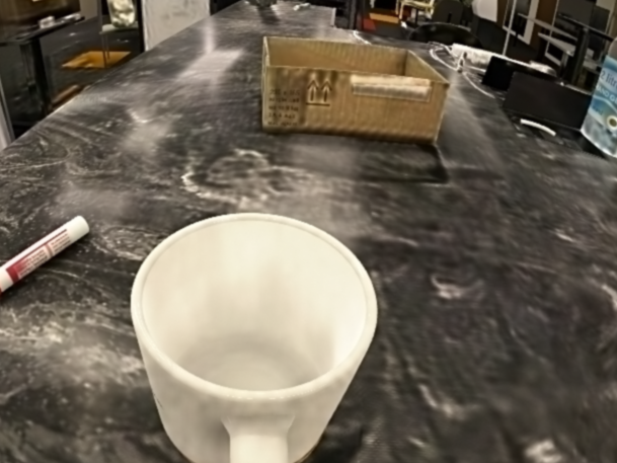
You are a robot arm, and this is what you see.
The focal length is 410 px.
> What depth does the camera see the hand sanitizer bottle at x=615, y=136 at?
61.6 cm.
> How far is the white mug at x=231, y=353 away from the hand sanitizer bottle at x=615, y=136?
78.0 cm.
> Give the depth of the brown cardboard box at x=396, y=96 relative to the camera.
47.7 cm.
